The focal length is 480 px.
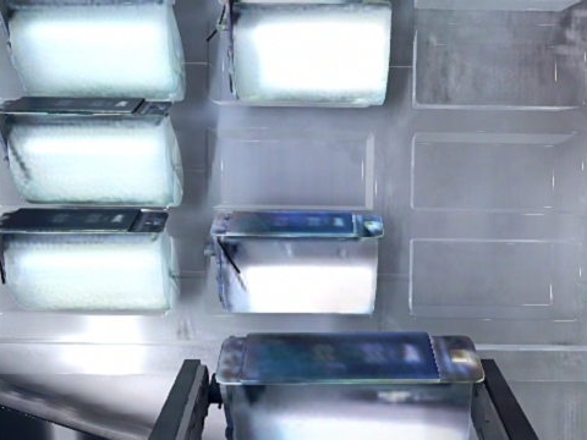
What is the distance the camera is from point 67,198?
0.219 meters

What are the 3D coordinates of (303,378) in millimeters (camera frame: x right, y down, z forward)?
(3, 42, 126)

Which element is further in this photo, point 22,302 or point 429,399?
point 22,302

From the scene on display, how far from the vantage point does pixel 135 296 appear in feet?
0.701

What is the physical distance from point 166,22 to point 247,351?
14.6 centimetres

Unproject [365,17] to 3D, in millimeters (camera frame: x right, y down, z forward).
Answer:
(30, -85, 200)

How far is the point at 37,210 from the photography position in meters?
0.213

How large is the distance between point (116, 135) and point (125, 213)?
33mm

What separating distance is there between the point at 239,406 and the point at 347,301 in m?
0.087

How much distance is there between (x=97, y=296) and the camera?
21.4 cm

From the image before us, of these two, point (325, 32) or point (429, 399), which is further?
point (325, 32)

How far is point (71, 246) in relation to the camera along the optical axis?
208 millimetres

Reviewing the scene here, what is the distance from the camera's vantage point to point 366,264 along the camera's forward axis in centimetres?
20.4

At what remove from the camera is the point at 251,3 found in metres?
0.202

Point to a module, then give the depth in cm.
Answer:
[77,148], 20.8 cm

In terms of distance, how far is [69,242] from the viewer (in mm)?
207

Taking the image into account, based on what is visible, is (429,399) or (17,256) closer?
(429,399)
